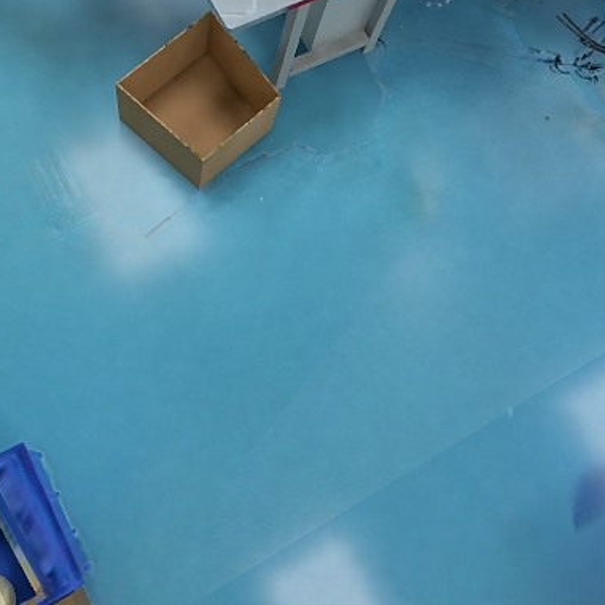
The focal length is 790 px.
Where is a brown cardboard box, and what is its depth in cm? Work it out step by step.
Location: (204, 78)
Edges: (147, 144), (250, 59)
Span in the image = √((250 - 147)² + (144 - 59)²) = 134 px
True span ≈ 41.1 cm
Depth = focal length × true span / span in the image = 790 × 41.1 / 134 = 242.3 cm
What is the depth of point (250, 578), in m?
2.108
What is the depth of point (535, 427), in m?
2.367
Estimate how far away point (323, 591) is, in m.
2.128
